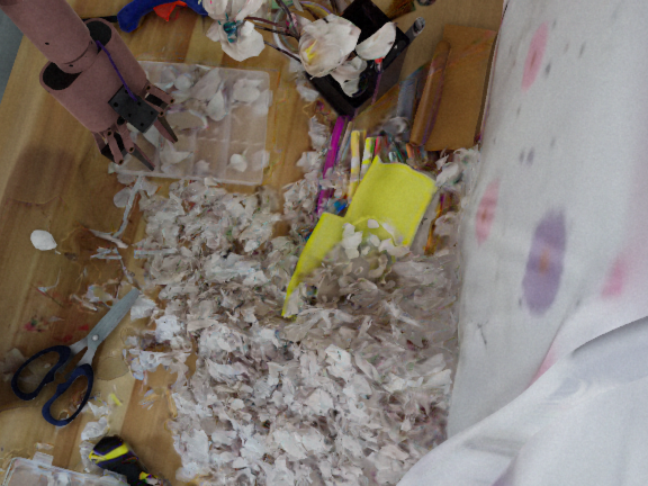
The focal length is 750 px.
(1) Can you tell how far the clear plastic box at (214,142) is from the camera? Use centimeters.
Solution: 94.8 cm
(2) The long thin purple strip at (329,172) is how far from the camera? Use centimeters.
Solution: 94.6 cm
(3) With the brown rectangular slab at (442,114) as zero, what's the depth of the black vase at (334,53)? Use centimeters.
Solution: -15.0 cm
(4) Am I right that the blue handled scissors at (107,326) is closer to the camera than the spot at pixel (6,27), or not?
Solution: Yes
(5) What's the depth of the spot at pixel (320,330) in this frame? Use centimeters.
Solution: 82.9 cm
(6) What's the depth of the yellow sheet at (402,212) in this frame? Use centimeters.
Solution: 92.3 cm
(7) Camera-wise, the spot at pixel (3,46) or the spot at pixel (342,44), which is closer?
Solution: The spot at pixel (342,44)
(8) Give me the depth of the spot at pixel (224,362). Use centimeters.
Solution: 87.5 cm
